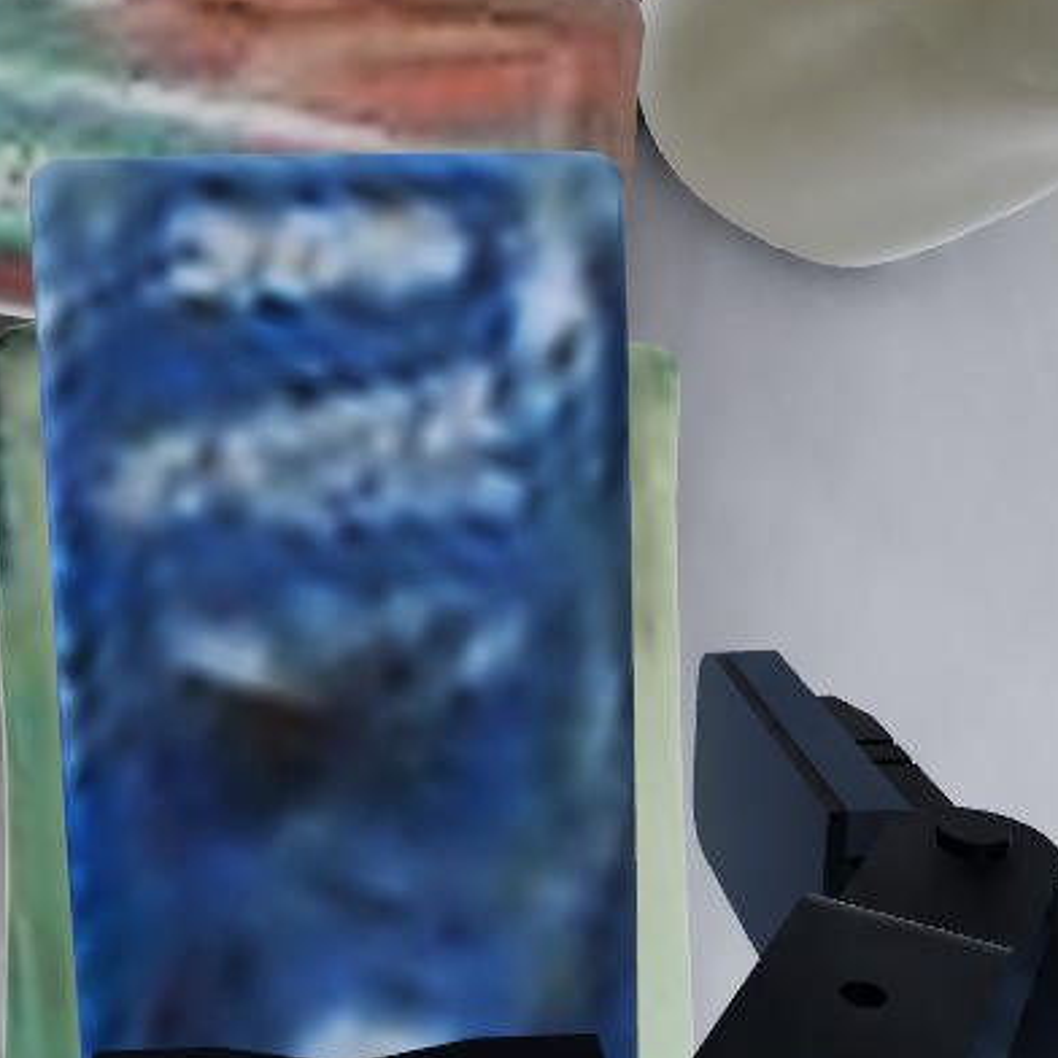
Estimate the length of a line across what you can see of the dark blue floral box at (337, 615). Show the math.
Actual size ~ 4.9 cm
Edge pixels: (54, 622), (634, 608)
Size in the image = sqrt((634 - 54)**2 + (622 - 608)**2) = 580 px
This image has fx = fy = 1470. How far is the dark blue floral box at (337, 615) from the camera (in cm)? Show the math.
Depth = focal length * actual size / size in the image = 1470 * 4.9 / 580 = 12.4 cm
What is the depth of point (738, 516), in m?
0.263
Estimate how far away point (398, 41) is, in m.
0.209
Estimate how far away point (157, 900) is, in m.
0.124
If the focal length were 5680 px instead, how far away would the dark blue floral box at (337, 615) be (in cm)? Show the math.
Depth = focal length * actual size / size in the image = 5680 * 4.9 / 580 = 48.0 cm
